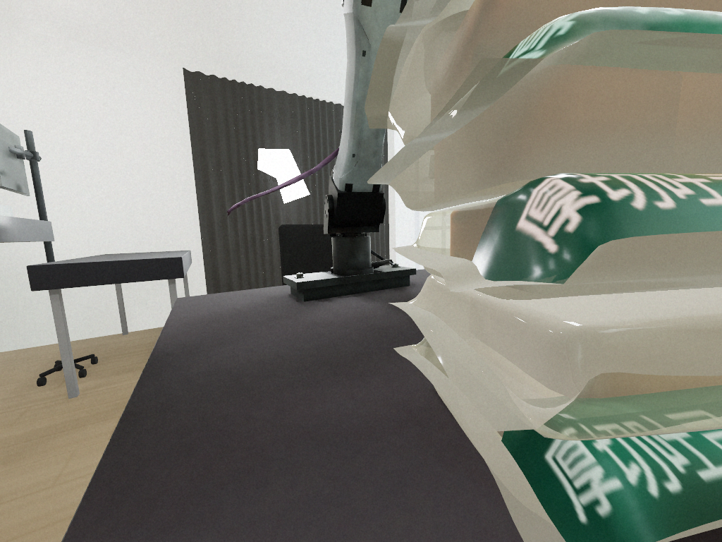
With the wrapped bread pack at [519, 240] set to zero depth, the spot at [283, 257] sits at 124.9 cm.
The spot at [599, 181] has a depth from the camera of 6.5 cm.
Looking at the spot at [381, 221] and the spot at [601, 237], the camera sits closer to the spot at [601, 237].
Measured in 3D, the distance from the spot at [601, 237] to the spot at [381, 221] is 37.8 cm.
From where the picture was taken, the spot at [343, 280] is about 40.0 cm away.
